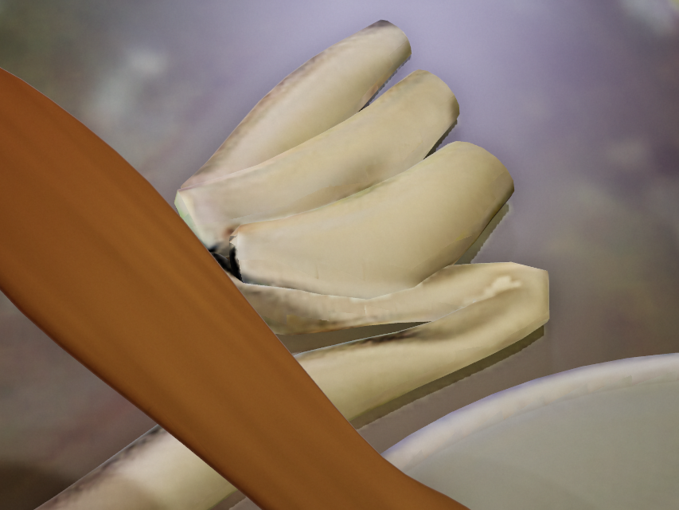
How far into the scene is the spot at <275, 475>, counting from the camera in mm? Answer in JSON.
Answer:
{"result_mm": 245}
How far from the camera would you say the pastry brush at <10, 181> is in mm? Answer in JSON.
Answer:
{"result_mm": 239}
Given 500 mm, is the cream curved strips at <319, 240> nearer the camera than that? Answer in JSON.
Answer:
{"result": true}
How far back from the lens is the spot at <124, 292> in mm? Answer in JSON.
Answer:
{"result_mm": 242}
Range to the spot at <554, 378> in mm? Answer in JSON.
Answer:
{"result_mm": 265}
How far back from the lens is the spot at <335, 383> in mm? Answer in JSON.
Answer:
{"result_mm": 343}
